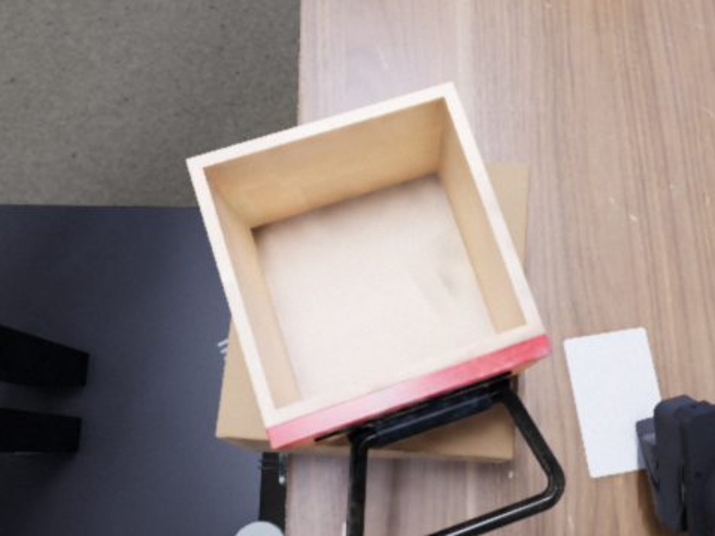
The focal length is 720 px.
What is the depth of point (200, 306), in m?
1.091
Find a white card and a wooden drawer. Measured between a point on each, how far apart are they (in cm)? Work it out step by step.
White card: at (620, 375), depth: about 45.9 cm
Wooden drawer: at (412, 266), depth: about 37.4 cm
Gap across the image: about 14.3 cm
Depth gap = 45.9 - 37.4 = 8.5 cm
Total distance = sqrt(gap across the image^2 + depth gap^2) = sqrt(14.3^2 + 8.5^2) = 16.6 cm
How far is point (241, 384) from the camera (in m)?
0.362
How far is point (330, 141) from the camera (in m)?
0.305
